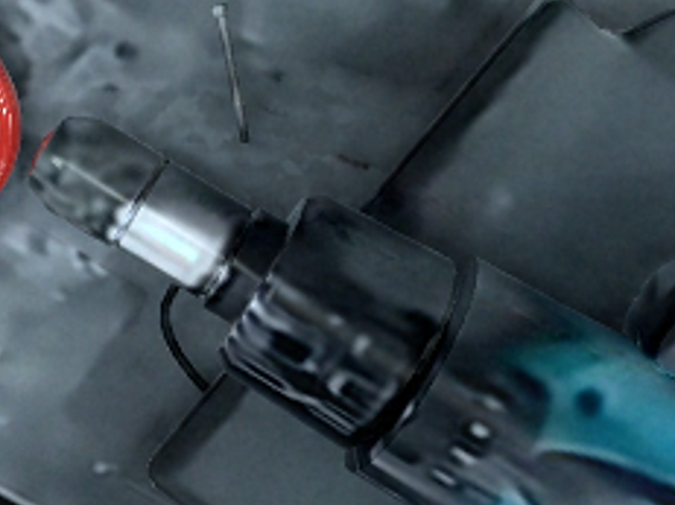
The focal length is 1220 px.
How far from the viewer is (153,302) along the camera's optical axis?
1.092 ft

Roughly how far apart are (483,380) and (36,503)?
0.470 feet

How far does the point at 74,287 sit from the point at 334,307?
0.293 feet

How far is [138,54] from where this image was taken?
31.5 cm

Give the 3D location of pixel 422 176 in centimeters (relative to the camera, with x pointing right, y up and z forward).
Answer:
(2.2, 2.0, 31.8)

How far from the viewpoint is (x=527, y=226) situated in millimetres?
323

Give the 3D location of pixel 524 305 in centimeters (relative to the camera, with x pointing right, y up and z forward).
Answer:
(4.4, -1.2, 29.0)

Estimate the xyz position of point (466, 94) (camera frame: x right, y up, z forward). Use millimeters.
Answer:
(33, 41, 314)

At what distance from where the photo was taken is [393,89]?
32.2 cm

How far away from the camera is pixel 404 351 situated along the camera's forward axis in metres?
0.278

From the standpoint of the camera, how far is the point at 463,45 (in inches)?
12.60

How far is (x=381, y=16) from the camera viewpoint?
31.7 cm

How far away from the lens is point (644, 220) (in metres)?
0.324

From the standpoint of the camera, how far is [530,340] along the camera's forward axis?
0.283 meters

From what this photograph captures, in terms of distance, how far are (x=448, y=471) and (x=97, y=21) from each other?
14.4cm
